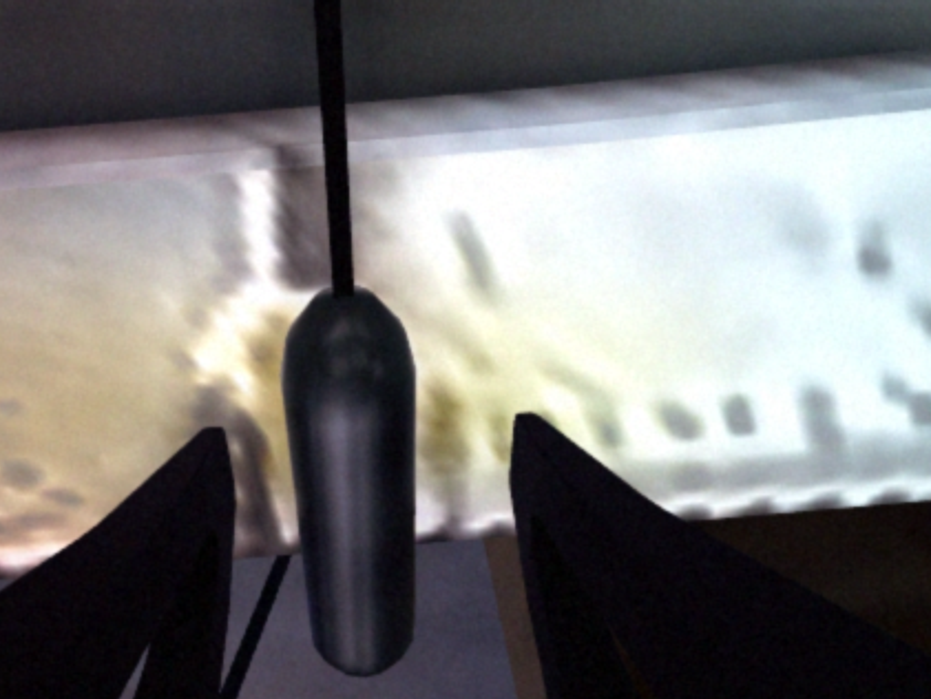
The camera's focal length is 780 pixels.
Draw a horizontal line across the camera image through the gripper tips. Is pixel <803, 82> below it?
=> No
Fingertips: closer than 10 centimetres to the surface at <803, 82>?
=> Yes
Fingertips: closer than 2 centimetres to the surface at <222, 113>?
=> No
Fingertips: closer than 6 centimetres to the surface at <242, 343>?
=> Yes
